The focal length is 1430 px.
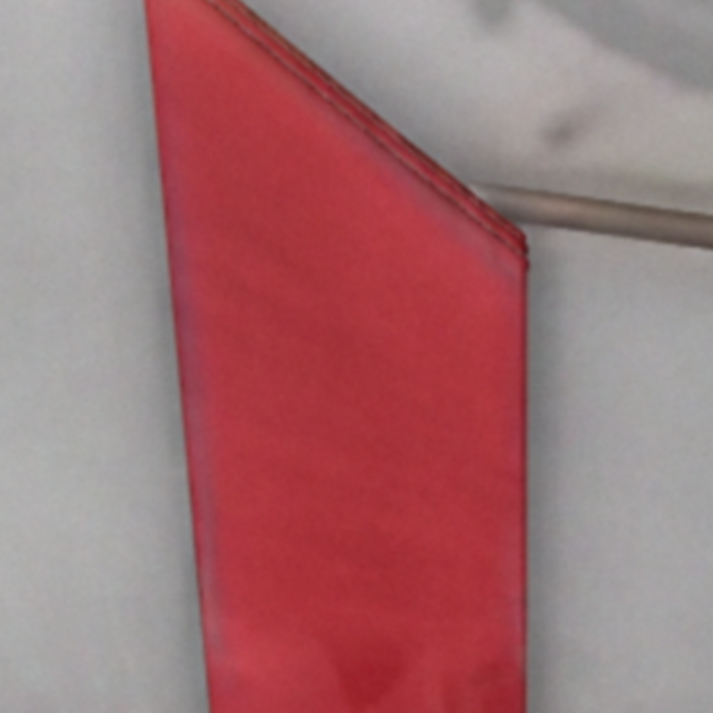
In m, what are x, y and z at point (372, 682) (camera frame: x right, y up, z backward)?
(0.002, -0.034, -0.145)

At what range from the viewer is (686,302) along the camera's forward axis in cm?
14.3

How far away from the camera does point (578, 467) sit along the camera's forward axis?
149 millimetres

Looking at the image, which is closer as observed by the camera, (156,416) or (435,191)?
(435,191)

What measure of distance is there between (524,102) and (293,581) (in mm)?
52

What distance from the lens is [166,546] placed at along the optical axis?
155mm

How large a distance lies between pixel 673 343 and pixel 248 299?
1.73 inches

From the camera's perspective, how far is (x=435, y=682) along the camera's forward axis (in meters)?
0.145

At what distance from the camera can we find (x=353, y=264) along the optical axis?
0.131 metres

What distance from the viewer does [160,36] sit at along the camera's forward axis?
12.6 cm

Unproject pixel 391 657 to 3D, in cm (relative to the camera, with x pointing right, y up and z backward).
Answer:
(0.4, -3.1, -14.4)

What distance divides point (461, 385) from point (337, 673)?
34mm

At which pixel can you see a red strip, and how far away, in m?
(315, 343), 0.134 m

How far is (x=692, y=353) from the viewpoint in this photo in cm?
14.5

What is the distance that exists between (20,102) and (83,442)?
1.39 inches

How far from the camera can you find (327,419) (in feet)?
0.447
